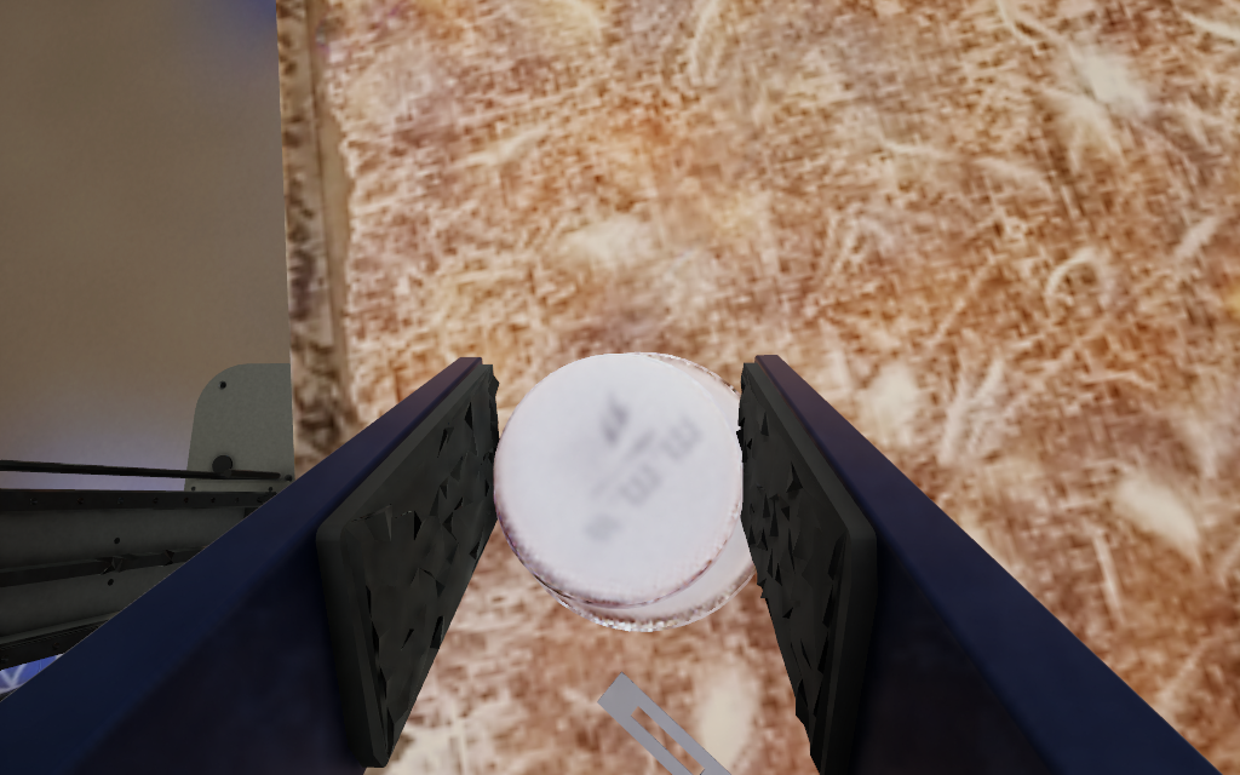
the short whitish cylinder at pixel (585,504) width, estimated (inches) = 1.5
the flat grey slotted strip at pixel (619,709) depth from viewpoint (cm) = 14.3
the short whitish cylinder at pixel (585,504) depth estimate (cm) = 9.1
